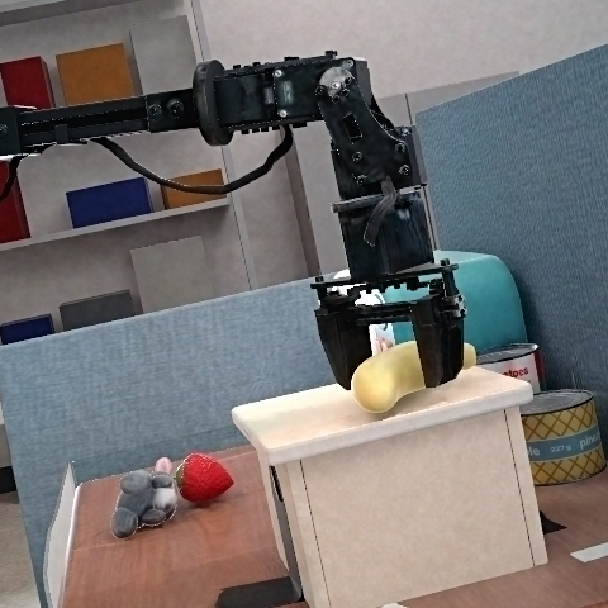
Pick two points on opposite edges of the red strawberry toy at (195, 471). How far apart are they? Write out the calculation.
True size ≈ 3.9 cm
Edge pixels: (186, 457), (213, 497)
Apparent size = √((213 − 186)² + (497 − 457)²) = 48 px
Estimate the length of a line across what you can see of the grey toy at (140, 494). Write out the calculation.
True size ≈ 4.5 cm
Edge pixels: (130, 472), (154, 525)
Apparent size = √((154 − 130)² + (525 − 472)²) = 58 px
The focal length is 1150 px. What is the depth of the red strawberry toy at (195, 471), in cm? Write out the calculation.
Depth = focal length × true size / apparent size = 1150 × 3.9 / 48 = 93.4 cm
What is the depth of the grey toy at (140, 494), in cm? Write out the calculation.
Depth = focal length × true size / apparent size = 1150 × 4.5 / 58 = 89.2 cm
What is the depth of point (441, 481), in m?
0.622
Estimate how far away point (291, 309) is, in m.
1.206
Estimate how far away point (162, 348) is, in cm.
118.0
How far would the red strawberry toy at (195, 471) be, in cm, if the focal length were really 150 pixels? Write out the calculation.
Depth = focal length × true size / apparent size = 150 × 3.9 / 48 = 12.2 cm
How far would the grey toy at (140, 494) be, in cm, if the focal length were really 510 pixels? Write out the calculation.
Depth = focal length × true size / apparent size = 510 × 4.5 / 58 = 39.6 cm
